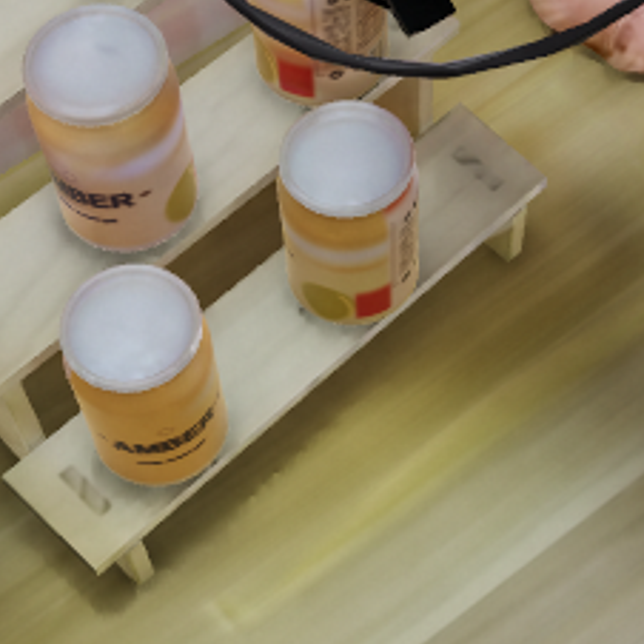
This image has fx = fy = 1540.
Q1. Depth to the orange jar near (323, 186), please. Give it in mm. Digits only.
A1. 673

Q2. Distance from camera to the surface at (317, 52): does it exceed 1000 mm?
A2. no

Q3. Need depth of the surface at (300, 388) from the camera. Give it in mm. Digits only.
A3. 726

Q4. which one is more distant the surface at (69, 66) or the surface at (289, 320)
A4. surface at (289, 320)

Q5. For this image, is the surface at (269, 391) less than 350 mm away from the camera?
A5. no

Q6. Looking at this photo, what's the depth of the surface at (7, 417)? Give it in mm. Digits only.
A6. 707

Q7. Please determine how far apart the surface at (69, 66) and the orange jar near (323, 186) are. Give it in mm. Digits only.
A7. 119

